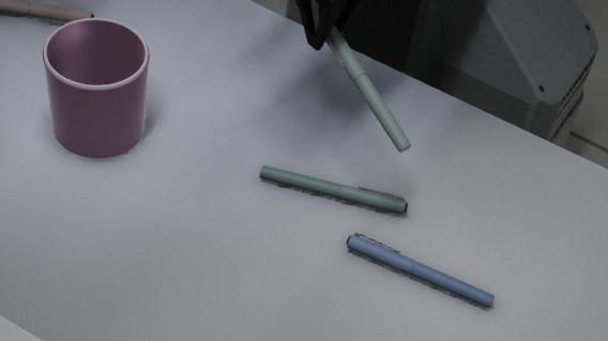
What width must the gripper clear to close on the pink pen holder cup?
A: 0.19 metres B: 0.09 metres C: 0.04 metres
=> B
Please tell me how long the pink pen holder cup is.
A: 0.13 metres B: 0.23 metres C: 0.07 metres
=> A
